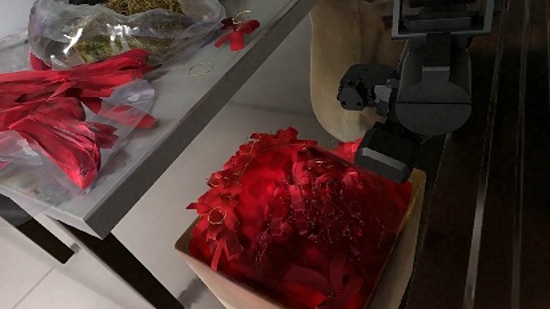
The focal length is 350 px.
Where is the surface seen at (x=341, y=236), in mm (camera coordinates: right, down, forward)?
(87, 107, 442)

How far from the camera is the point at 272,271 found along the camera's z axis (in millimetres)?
464

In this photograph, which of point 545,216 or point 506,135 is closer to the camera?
point 545,216

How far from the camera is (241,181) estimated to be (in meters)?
0.52

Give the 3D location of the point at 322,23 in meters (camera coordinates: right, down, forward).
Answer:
(0.121, -0.326, 0.871)

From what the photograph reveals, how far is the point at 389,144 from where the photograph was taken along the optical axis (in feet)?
1.20

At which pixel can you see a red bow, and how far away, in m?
(316, 279), 0.424 m

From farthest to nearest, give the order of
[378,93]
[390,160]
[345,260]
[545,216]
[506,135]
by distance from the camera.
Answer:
[506,135] → [545,216] → [345,260] → [378,93] → [390,160]

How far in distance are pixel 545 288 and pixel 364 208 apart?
0.23 metres

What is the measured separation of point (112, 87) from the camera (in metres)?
0.43

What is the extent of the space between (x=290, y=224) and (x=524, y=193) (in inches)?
13.57

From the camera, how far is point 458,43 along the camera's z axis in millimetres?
286

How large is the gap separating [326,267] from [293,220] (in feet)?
0.24

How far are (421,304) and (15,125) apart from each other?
1.614ft

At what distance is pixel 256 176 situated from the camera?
506 millimetres

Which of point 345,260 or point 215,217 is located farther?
point 215,217

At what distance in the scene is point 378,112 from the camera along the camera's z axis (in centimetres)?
39.8

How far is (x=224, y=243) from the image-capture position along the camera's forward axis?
0.50m
